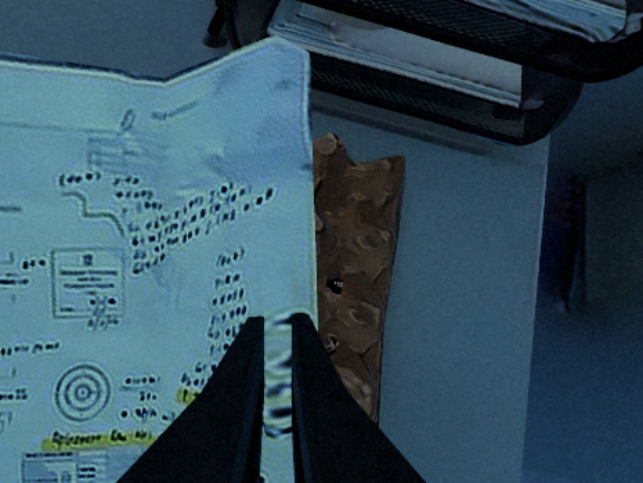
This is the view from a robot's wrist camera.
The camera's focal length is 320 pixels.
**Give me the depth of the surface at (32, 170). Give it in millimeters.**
approx. 115 mm

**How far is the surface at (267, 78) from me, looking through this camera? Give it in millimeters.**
approx. 121 mm

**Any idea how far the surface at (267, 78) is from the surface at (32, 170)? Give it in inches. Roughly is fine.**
approx. 4 in

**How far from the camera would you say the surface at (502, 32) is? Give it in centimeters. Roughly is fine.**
approx. 21 cm

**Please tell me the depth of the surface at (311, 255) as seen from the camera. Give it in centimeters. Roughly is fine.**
approx. 10 cm

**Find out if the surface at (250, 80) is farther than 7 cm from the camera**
yes

